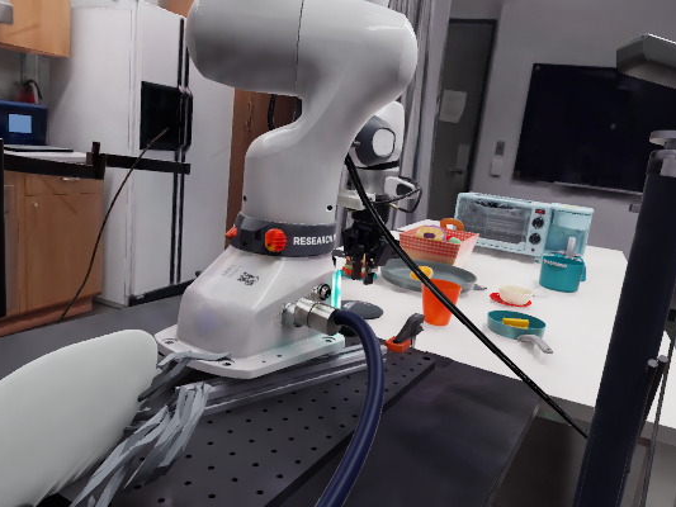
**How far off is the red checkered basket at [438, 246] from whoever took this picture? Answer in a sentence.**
The red checkered basket at [438, 246] has a depth from the camera of 144.9cm.

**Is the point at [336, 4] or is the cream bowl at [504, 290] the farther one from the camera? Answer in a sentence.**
Checking the point at [336, 4] against the cream bowl at [504, 290], the farther from the camera turns out to be the cream bowl at [504, 290].

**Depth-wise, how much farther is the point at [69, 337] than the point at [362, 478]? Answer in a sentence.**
Taking the point at [362, 478] as the reference, the point at [69, 337] is farther away by 23.6cm.

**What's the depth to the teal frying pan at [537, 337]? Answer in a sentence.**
The distance from the camera to the teal frying pan at [537, 337] is 93.5cm.

